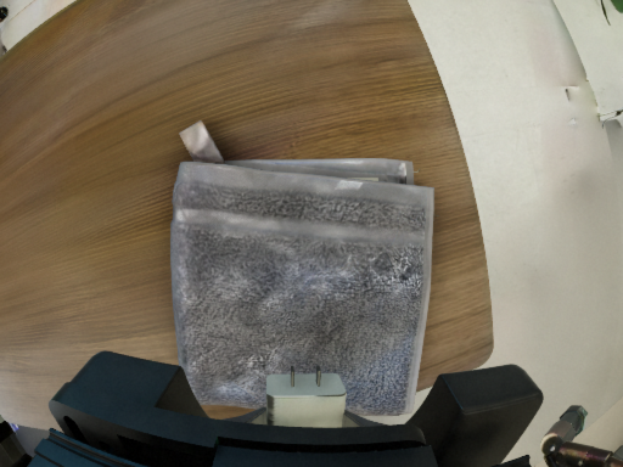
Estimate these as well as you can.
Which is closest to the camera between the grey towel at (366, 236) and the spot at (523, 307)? The grey towel at (366, 236).
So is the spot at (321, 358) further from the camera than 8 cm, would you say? Yep.
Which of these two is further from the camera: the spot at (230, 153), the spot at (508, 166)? The spot at (508, 166).
